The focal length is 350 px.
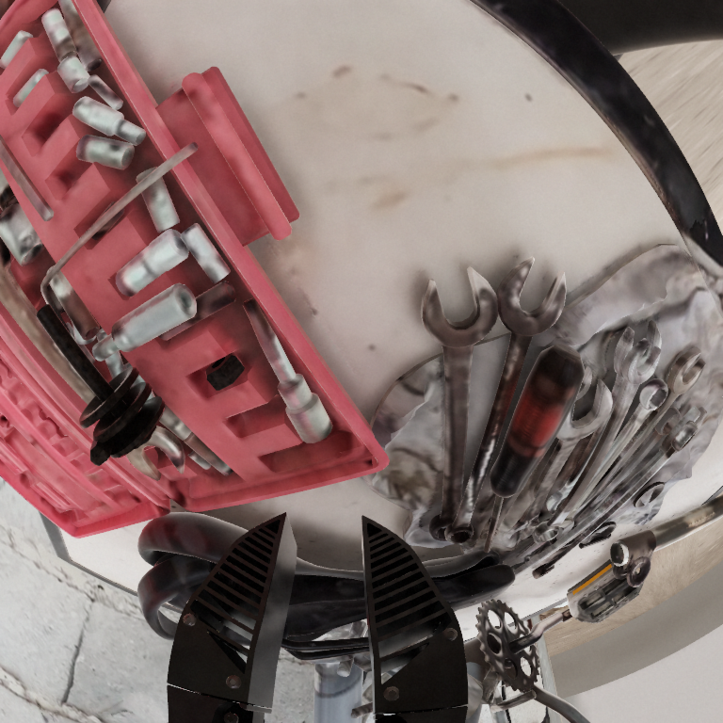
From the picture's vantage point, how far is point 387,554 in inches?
3.63

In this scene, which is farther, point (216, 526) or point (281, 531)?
point (216, 526)

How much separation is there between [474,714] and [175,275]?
39.4cm

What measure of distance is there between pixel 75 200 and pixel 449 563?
281 millimetres

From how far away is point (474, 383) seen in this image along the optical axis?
0.142m

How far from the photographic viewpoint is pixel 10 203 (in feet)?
0.271

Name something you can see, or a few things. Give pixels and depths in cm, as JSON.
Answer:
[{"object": "dark wrench", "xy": [510, 317], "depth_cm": 12.1}, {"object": "long wrench", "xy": [469, 330], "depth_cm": 12.5}, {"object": "loose socket", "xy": [101, 149], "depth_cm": 7.6}]

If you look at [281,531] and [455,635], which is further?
[281,531]

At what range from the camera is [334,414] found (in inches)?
5.71

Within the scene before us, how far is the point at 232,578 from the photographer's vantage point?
0.083m

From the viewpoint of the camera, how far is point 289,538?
106 millimetres

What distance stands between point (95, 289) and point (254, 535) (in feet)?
0.334

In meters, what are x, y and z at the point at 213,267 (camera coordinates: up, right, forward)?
(0.030, -0.047, 0.104)

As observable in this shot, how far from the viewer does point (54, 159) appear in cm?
7.3

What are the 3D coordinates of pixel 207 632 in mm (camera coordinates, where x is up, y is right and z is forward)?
(-71, -41, 68)

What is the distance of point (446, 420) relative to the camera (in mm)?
151

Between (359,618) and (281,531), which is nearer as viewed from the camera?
(281,531)

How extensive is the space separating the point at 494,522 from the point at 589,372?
104mm
